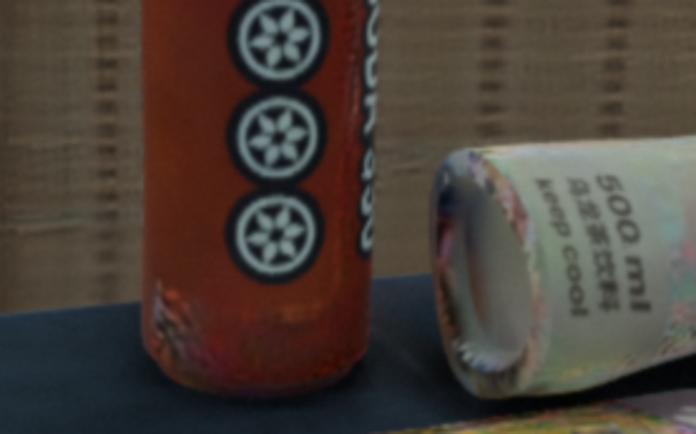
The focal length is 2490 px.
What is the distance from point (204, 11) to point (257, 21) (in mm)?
13

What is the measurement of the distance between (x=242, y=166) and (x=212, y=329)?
0.04 m

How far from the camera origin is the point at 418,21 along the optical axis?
1.26m

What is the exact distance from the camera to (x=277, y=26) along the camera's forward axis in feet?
1.90

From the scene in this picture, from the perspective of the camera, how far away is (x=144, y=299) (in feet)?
2.06

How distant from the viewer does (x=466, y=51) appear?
126.9 centimetres

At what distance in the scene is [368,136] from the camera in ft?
2.00

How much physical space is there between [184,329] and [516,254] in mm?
83

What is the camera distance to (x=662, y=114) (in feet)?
4.25

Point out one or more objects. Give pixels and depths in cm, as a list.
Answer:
- orange drink can [252,79]: 58.5 cm

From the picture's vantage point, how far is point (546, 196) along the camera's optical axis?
593 millimetres

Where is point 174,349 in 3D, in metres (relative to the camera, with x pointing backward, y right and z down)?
(-0.617, -0.043, 0.033)

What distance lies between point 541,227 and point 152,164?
0.10m

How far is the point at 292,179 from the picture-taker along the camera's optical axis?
0.59m

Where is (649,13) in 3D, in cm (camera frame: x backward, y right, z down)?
(-127.4, 15.5, -10.5)
